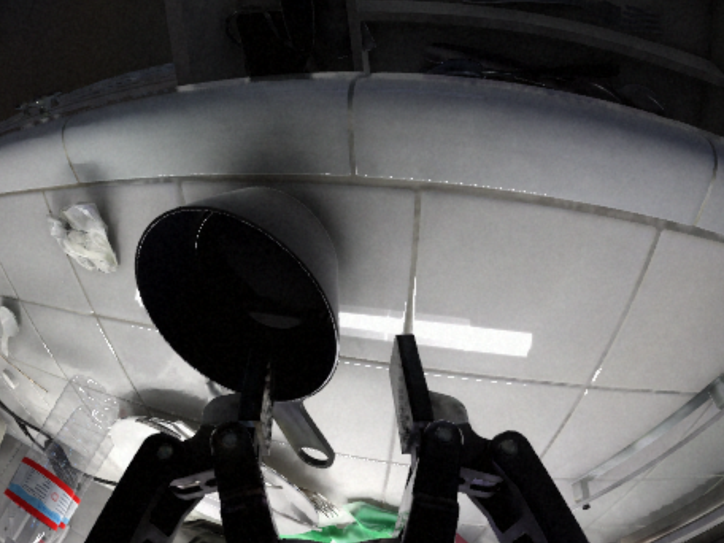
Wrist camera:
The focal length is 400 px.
From the end effector fingertips to the black pan-shaped container seen at (216, 258) it is 3 in.
The point at (585, 37) is positioned to the gripper's right.
To center on the point at (596, 21), the arm must translate right.
The along-axis distance from the fingertips to the point at (431, 2) works out to 8 in.
The left-right offset of the point at (431, 2) with respect to the end effector is 3 in to the right.
